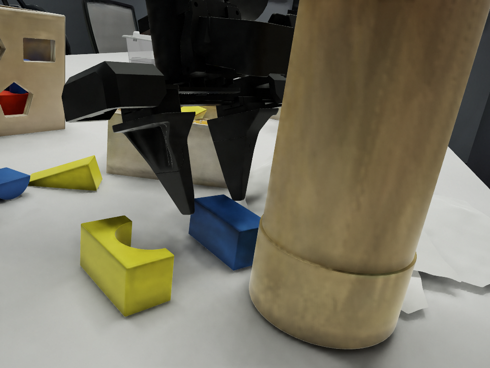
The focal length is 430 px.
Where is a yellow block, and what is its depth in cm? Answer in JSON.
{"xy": [123, 276], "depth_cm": 22.6}
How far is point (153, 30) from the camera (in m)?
0.302
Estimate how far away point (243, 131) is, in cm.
33.8
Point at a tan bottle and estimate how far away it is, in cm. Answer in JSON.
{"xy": [361, 110], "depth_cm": 19.1}
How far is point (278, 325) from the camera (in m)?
0.238
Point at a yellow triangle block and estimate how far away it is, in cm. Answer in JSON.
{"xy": [86, 176], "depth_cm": 38.4}
